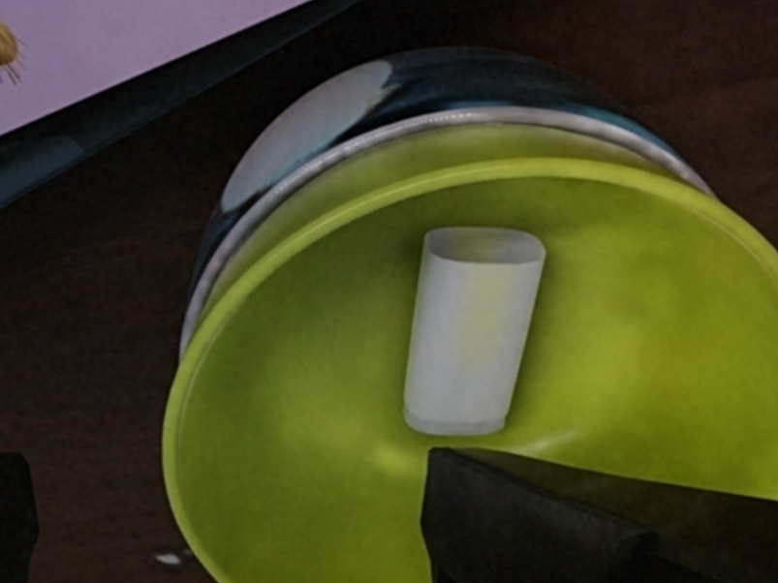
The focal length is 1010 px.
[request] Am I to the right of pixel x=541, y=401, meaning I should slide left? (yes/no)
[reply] no
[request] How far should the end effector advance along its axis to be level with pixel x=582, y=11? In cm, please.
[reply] 14.2 cm
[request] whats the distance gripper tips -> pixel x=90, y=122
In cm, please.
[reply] 11.2 cm
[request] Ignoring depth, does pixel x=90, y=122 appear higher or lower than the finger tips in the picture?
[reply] higher
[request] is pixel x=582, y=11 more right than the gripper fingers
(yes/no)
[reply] yes
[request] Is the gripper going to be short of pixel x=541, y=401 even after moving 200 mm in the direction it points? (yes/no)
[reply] no
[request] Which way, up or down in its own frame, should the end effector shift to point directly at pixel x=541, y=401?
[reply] down
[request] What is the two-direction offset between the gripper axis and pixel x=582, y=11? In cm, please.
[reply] 6.6 cm to the right, then 4.5 cm up
